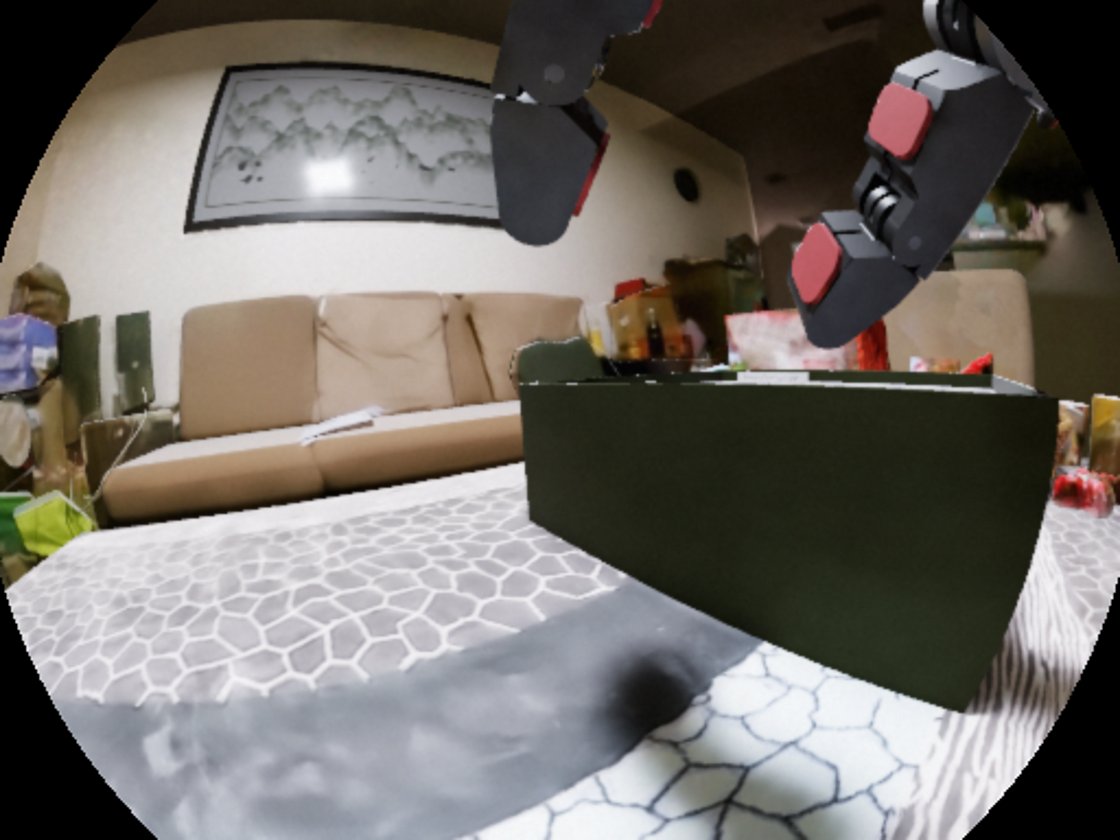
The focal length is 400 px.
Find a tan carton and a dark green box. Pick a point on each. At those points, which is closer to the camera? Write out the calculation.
Tan carton: at (659, 333), depth ≈ 201.0 cm
Dark green box: at (705, 486), depth ≈ 17.9 cm
Compare the depths: 17.9 < 201.0
Closer: dark green box
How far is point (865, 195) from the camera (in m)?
0.11
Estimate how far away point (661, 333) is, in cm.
200.8
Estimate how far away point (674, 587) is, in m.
0.20
